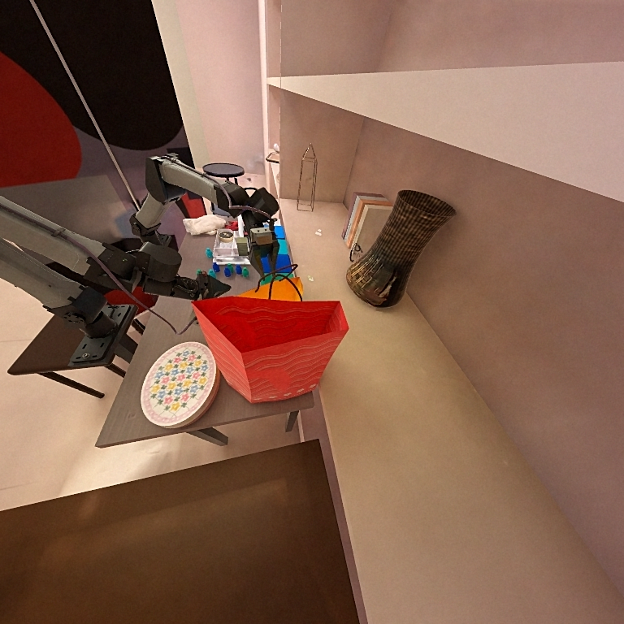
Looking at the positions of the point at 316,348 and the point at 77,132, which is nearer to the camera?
the point at 316,348

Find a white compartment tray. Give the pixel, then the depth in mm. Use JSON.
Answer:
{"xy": [226, 252], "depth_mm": 890}

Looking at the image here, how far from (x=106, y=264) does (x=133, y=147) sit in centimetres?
102.6

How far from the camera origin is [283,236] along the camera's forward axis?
0.875m

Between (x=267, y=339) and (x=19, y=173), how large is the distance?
1212 mm

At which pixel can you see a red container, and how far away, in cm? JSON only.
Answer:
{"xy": [265, 364], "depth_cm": 30.3}

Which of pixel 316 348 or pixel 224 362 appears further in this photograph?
pixel 224 362

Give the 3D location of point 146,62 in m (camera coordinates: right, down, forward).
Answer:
(-0.748, -1.126, 0.839)

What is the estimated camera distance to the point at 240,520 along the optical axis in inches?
17.98

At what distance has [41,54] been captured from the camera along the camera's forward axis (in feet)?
2.110

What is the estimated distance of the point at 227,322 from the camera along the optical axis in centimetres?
35.8

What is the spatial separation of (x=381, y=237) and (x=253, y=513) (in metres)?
0.896

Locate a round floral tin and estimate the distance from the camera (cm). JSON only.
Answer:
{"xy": [179, 396], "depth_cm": 44.4}

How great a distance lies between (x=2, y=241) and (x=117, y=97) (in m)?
0.973

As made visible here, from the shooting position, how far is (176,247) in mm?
1341

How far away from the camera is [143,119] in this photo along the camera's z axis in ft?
2.990

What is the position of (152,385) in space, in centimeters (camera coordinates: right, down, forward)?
(-38.7, 17.8, 45.0)

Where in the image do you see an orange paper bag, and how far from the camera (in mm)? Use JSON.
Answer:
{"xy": [275, 289], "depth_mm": 529}

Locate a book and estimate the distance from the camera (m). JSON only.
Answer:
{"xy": [352, 234], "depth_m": 0.945}

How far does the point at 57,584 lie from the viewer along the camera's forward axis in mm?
369

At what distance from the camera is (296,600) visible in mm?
396

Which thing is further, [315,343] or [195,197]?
[195,197]

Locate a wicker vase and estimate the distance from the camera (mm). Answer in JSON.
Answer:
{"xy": [418, 217], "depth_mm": 549}
